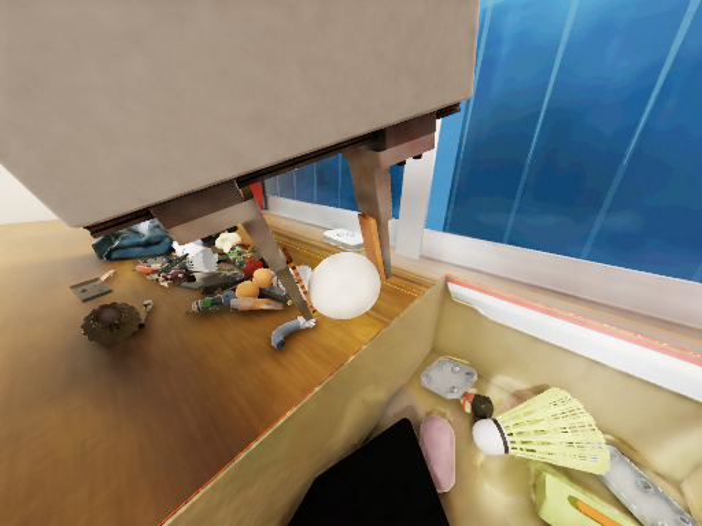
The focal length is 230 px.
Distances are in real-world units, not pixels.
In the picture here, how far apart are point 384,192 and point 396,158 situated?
16mm

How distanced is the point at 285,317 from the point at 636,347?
392 mm

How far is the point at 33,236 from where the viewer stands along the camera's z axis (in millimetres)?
739

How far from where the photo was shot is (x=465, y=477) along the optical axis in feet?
0.625

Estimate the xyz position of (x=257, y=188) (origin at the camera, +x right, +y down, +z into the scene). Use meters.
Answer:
(-0.297, -0.236, 0.740)

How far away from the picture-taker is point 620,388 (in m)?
0.201

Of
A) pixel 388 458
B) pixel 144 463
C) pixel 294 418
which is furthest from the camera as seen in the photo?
pixel 144 463

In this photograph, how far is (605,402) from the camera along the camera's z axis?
0.210 metres

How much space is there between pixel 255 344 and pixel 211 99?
0.327 metres

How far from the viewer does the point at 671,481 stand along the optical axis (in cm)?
19.2

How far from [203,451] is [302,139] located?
26.8 centimetres

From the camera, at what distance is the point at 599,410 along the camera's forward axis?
214mm

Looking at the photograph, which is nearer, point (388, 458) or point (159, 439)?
point (388, 458)

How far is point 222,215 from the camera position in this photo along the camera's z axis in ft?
0.237

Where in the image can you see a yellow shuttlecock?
(491, 429)

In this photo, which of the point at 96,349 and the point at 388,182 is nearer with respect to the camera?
the point at 388,182

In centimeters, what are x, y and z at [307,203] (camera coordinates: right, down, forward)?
(-11.6, -16.0, 62.6)

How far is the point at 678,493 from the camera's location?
185 millimetres

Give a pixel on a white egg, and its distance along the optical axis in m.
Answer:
(342, 274), 0.115 m
